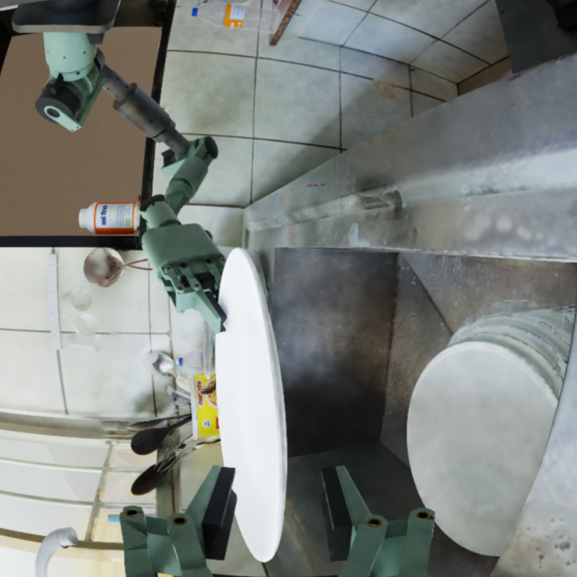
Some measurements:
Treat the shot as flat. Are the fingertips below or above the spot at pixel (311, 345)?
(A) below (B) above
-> (A) below
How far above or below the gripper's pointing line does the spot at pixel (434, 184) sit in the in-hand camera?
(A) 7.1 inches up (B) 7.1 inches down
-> (A) 7.1 inches up
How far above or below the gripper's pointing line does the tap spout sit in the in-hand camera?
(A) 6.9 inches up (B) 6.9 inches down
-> (B) 6.9 inches down
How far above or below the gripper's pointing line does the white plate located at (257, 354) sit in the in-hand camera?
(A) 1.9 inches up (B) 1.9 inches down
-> (A) 1.9 inches up
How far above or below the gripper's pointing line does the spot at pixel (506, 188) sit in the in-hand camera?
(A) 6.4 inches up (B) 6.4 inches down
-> (A) 6.4 inches up
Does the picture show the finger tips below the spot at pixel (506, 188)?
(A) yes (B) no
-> (A) yes
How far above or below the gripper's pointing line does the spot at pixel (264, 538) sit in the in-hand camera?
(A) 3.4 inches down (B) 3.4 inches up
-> (A) 3.4 inches down
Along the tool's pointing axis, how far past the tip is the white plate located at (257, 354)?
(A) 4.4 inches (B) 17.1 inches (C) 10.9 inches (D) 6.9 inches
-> (A) 4.4 inches
